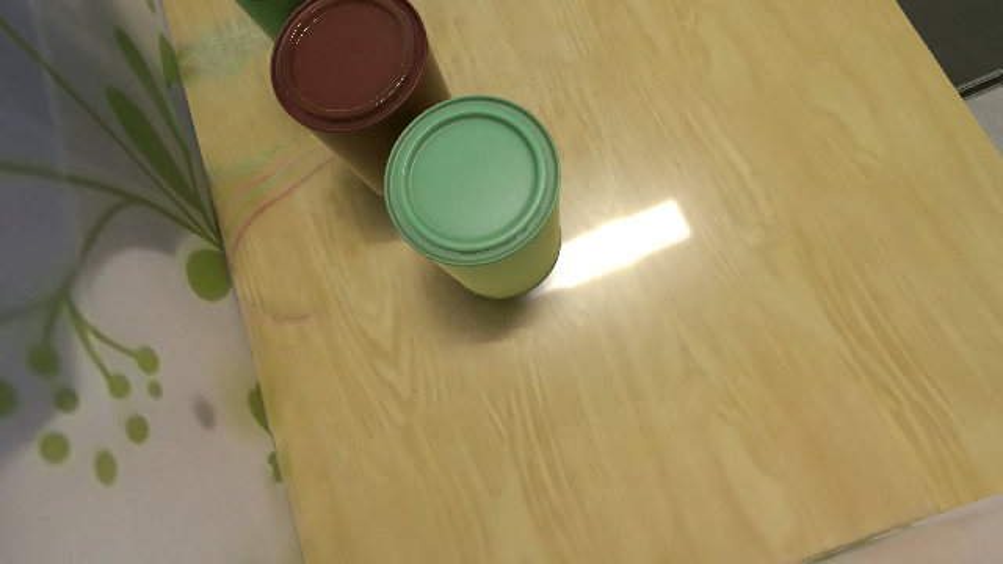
[INFO] the green lid at (467, 180) depth value: 28 centimetres.
[INFO] width of the green lid at (467, 180) in scene: 9 centimetres.
[INFO] the green jar at (496, 273) distance from viewpoint: 30 centimetres.
[INFO] distance between the green jar at (496, 273) and the dark red lid at (333, 43): 18 centimetres.
[INFO] the green jar at (496, 273) width, estimated: 10 centimetres.
